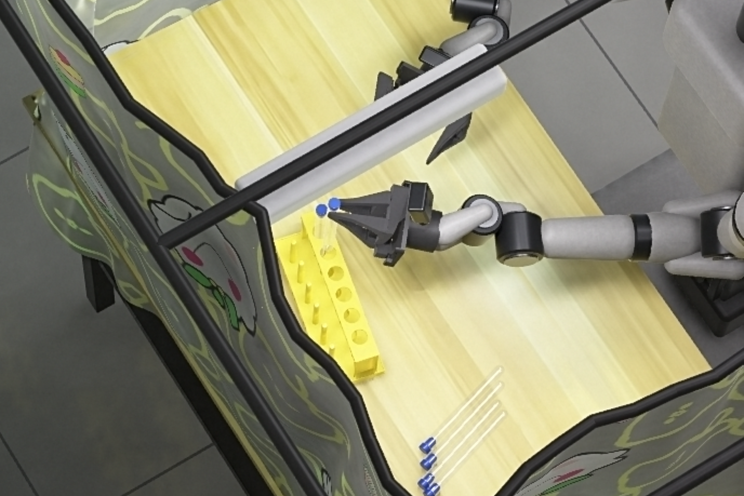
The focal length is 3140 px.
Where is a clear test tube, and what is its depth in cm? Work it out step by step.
Pixel: (442, 481)
Endpoints: (431, 491), (507, 409)
Size in the image = √((507 − 431)² + (491 − 409)²) = 112 px
Actual size ≈ 15.5 cm
Depth = focal length × actual size / size in the image = 3140 × 15.5 / 112 = 434.6 cm
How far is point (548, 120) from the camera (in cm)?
521.5
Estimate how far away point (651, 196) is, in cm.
495.7
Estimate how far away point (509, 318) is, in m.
4.301
